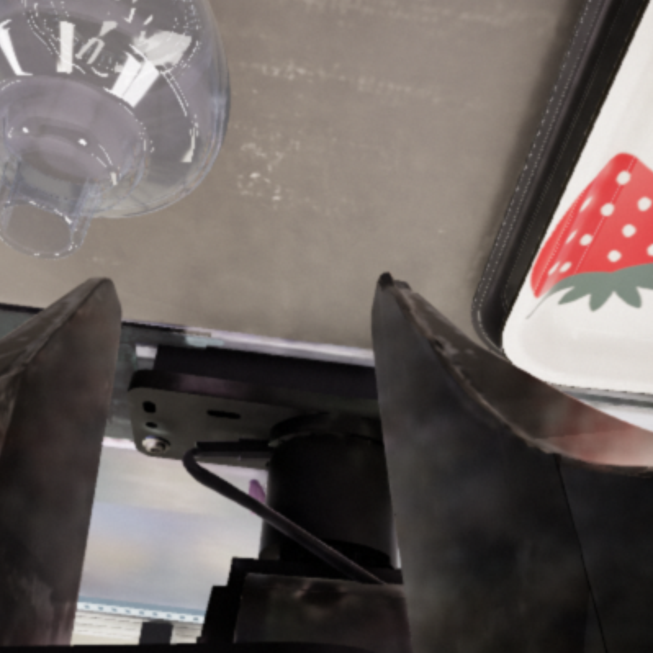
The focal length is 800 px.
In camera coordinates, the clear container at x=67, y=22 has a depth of 17.1 cm.
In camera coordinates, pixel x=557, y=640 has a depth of 7.1 cm.
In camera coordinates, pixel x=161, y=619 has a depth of 78.0 cm.
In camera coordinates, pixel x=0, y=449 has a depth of 9.3 cm.
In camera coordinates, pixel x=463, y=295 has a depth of 33.4 cm.
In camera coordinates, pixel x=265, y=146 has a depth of 27.2 cm.
